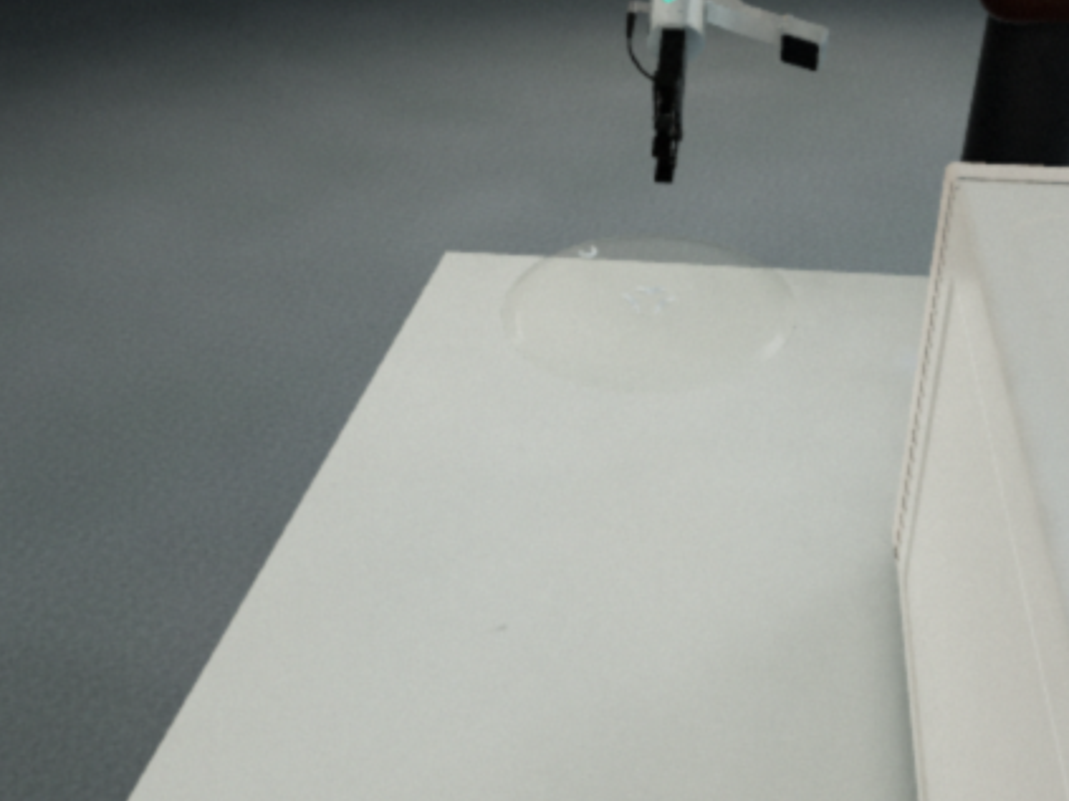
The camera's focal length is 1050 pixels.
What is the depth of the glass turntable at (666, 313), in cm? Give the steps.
Real span: about 23.9 cm
Edges: (500, 313), (796, 313)
Apparent span = 796 - 500 = 296 px
Depth = focal length * real span / apparent span = 1050 * 23.9 / 296 = 84.8 cm
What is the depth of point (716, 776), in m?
0.511
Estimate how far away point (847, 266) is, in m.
2.402
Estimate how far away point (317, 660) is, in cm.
57.4
